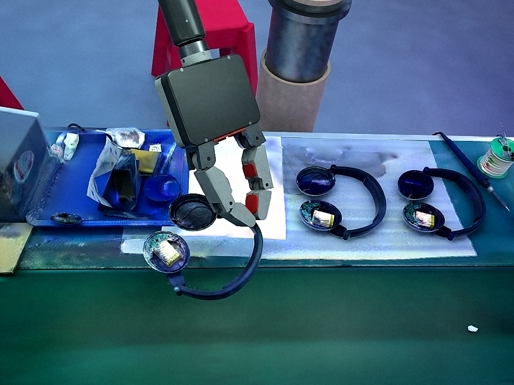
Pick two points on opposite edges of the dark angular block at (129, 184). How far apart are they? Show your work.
Actual size ≈ 12.3 cm
Edge pixels: (124, 218), (134, 153)
Size in pixels = √((134 - 124)² + (218 - 153)²) = 66 px
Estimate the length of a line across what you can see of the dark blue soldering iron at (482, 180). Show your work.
Actual size ≈ 19.6 cm
Edge pixels: (445, 141), (506, 205)
Size in pixels = √((506 - 445)² + (205 - 141)²) = 88 px
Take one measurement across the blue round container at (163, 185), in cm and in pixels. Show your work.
Actual size ≈ 6.8 cm
Edge pixels: (149, 201), (173, 176)
Size in pixels = √((173 - 149)² + (201 - 176)²) = 35 px
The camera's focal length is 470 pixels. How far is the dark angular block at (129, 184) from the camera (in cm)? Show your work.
Depth = focal length · actual size / size in pixels = 470 · 12.3 / 66 = 87.6 cm
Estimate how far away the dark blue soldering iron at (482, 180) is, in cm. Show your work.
Depth = focal length · actual size / size in pixels = 470 · 19.6 / 88 = 104.7 cm
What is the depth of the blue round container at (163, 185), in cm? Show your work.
Depth = focal length · actual size / size in pixels = 470 · 6.8 / 35 = 91.3 cm
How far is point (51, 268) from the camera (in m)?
0.797
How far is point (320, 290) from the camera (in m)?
0.829
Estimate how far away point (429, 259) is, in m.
0.884
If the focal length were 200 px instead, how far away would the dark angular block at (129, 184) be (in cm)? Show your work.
Depth = focal length · actual size / size in pixels = 200 · 12.3 / 66 = 37.3 cm
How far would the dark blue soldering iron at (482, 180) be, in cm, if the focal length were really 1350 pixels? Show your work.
Depth = focal length · actual size / size in pixels = 1350 · 19.6 / 88 = 300.7 cm
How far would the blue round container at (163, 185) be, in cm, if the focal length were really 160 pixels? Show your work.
Depth = focal length · actual size / size in pixels = 160 · 6.8 / 35 = 31.1 cm
